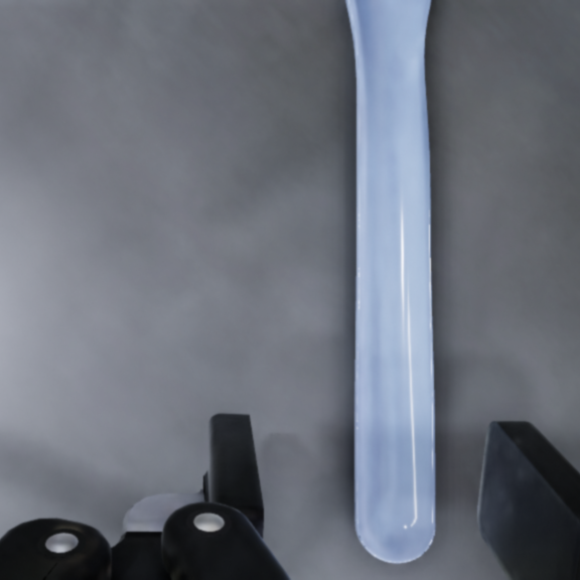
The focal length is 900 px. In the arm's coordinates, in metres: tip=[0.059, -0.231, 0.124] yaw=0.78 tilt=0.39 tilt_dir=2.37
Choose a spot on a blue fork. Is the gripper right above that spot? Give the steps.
Blue fork: pixel (400, 302)
Spot straight below the gripper: (337, 457)
Error right in the image ≈ 0.013 m
Error up in the image ≈ 0.033 m
Image right, in the arm's axes = (cos(yaw), sin(yaw)) = (cos(0.78), sin(0.78)) = (0.711, 0.703)
Image up, in the arm's axes = (-sin(yaw), cos(yaw)) = (-0.703, 0.711)
Move = error right * image right + error up * image up = 0.013 * (0.711, 0.703) + 0.033 * (-0.703, 0.711) = (-0.014, 0.033) m
New position = tip + move = (0.059, -0.231) + (-0.014, 0.033) = (0.045, -0.198) m
Distance to move = sqrt((-0.014)^2 + 0.033^2) = 0.036 m
Lined up (within 0.02 m)? 0.036 >= 0.02, so no
